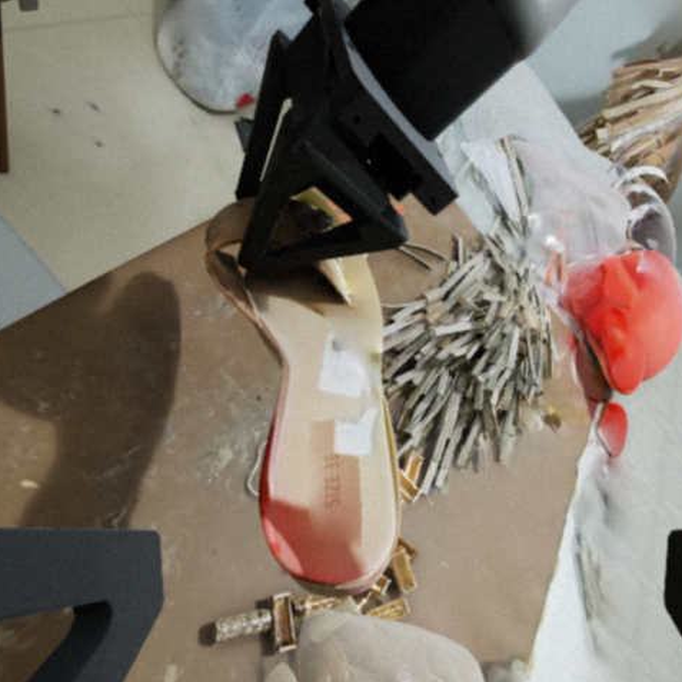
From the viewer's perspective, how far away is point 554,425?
545 mm

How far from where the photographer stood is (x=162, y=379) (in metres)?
0.362

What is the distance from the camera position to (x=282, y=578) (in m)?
0.326

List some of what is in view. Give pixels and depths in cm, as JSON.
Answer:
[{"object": "red plastic bag", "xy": [619, 322], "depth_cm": 63.0}, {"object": "beige sandal", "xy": [353, 526], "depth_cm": 17.8}]

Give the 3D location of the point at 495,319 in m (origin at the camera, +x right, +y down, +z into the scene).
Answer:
(0.160, -0.019, 0.484)

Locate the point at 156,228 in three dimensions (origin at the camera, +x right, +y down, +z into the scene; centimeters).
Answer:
(-43.7, -25.8, 130.1)

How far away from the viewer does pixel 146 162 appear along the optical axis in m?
1.387

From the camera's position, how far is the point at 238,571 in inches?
12.46

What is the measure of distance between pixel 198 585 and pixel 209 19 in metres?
1.552

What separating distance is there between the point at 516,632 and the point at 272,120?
16.96 inches

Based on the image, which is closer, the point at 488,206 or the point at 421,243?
the point at 421,243

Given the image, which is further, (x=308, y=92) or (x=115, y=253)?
(x=115, y=253)

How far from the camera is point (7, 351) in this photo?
328 millimetres

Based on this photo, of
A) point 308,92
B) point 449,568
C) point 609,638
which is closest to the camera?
point 308,92

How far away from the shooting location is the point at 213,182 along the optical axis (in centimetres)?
146.3

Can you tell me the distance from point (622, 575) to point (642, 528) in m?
0.088

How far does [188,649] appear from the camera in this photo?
28.1 cm

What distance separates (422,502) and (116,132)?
4.361 ft
